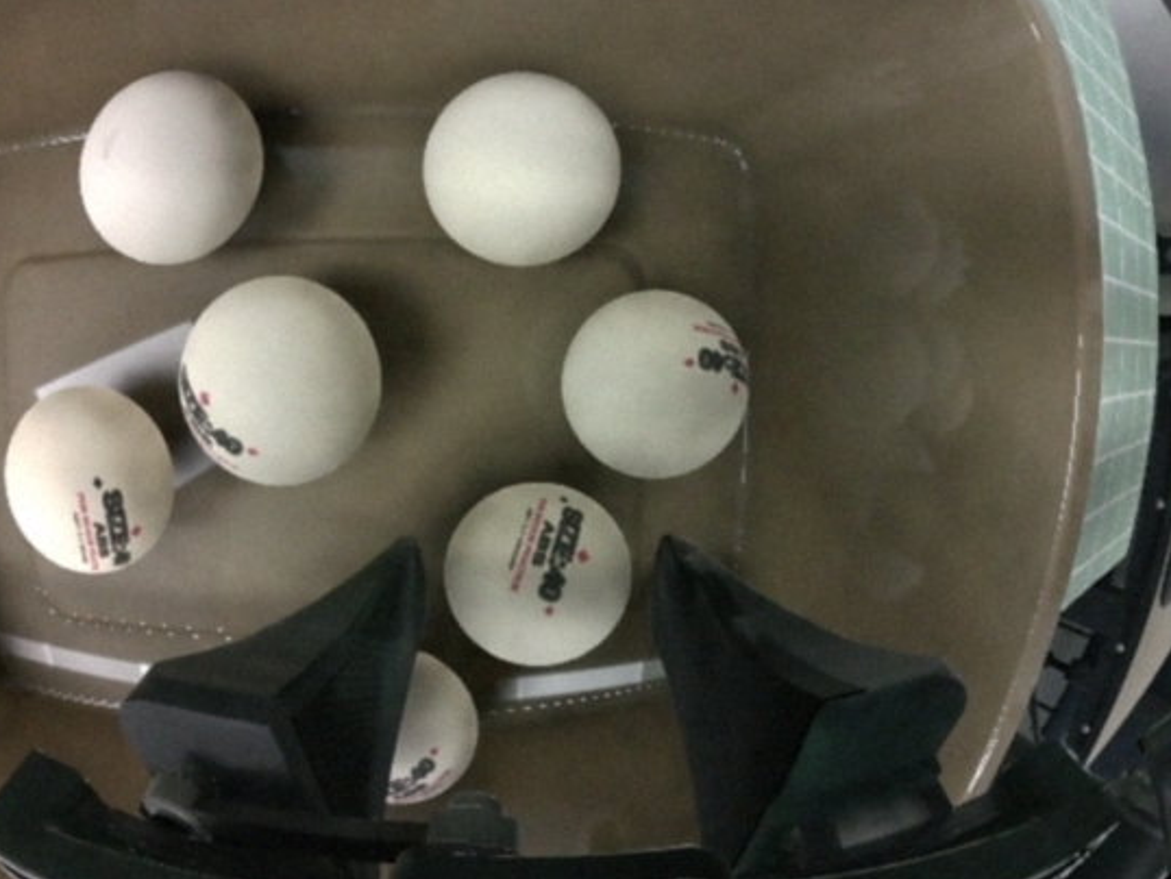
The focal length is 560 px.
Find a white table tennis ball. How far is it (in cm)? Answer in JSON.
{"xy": [486, 166], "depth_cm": 9.1}
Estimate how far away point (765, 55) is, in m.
0.104
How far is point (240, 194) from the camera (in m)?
0.092
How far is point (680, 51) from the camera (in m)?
0.105
